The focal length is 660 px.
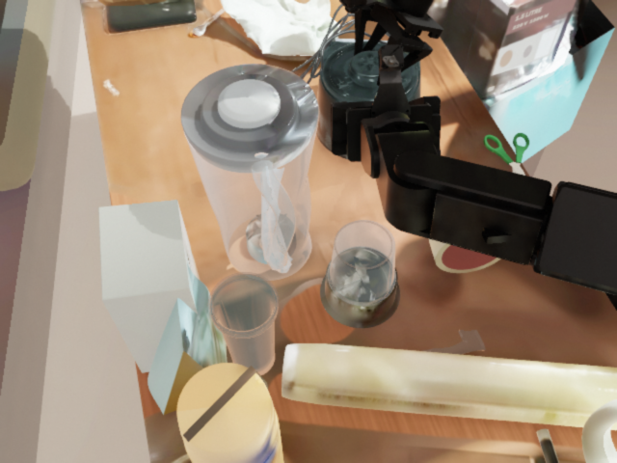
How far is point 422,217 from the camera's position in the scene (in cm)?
66.6

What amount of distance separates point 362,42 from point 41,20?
1608 millimetres

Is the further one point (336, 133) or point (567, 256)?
point (336, 133)

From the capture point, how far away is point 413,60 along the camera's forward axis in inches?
33.79

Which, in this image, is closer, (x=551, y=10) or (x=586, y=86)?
(x=551, y=10)

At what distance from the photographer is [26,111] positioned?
74.00 inches

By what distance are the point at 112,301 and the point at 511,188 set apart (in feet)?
1.302

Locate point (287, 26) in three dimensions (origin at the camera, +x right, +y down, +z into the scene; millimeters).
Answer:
(-34, -337, 1079)

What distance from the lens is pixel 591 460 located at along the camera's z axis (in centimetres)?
62.8

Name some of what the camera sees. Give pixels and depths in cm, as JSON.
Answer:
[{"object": "clear blender jar", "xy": [250, 157], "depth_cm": 63.6}, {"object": "light grey box", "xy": [138, 287], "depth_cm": 63.8}, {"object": "black phone", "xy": [167, 13], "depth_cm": 115.3}, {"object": "translucent tumbler", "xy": [256, 312], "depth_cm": 74.2}, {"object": "clear blender cup", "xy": [362, 243], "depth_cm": 74.3}]

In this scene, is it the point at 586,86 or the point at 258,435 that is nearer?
the point at 258,435

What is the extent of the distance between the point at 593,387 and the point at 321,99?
49.7 centimetres

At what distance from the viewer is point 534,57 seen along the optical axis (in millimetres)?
1343

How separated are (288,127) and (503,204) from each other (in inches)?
8.65

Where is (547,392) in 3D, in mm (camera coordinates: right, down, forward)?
(250, 168, 687)

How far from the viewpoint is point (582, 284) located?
57.8 cm

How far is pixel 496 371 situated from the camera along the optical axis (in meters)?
0.698

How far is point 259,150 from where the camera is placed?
0.647 meters
